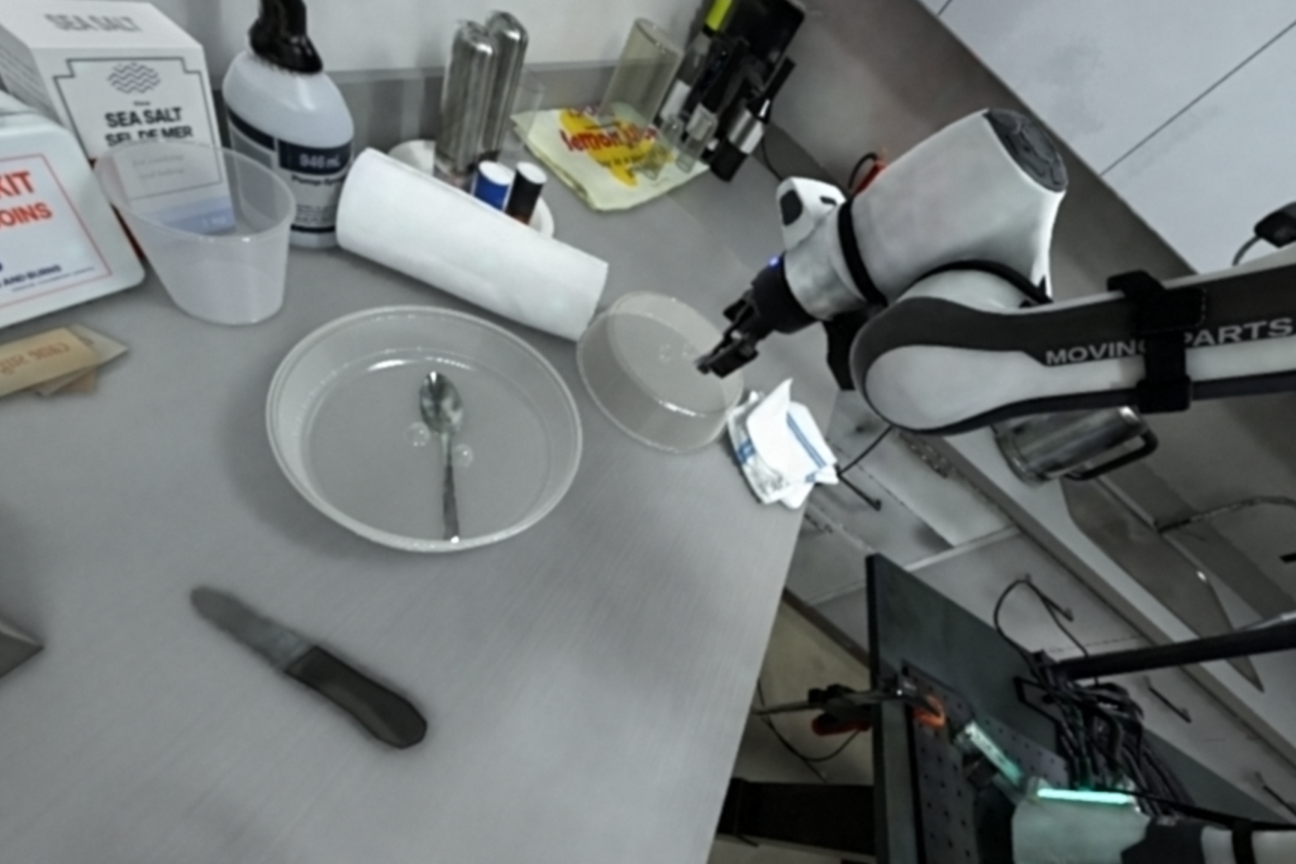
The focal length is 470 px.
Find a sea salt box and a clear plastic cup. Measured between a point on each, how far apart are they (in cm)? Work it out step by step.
Sea salt box: pixel (78, 65), depth: about 31.0 cm
Clear plastic cup: pixel (218, 200), depth: about 41.5 cm
Difference across the image: about 3.5 cm
Depth difference = 41.5 - 31.0 = 10.5 cm
Straight-line distance = sqrt(difference across the image^2 + depth difference^2) = sqrt(3.5^2 + 10.5^2) = 11.1 cm
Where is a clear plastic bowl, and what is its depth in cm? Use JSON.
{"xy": [381, 459], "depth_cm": 43.2}
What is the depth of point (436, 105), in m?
0.66
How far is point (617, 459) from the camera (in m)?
0.57
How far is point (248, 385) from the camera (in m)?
0.41
